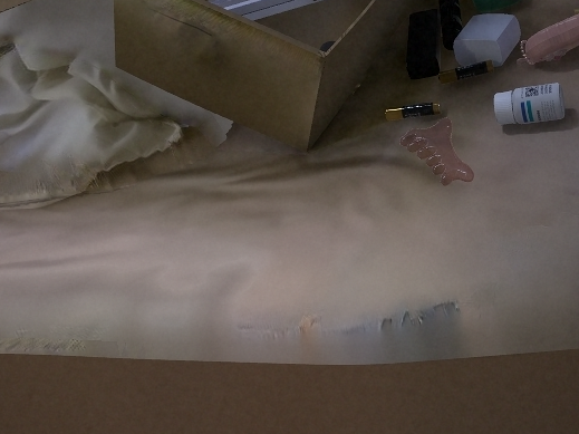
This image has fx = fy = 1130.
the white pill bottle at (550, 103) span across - 0.026 metres
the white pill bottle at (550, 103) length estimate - 0.040 metres
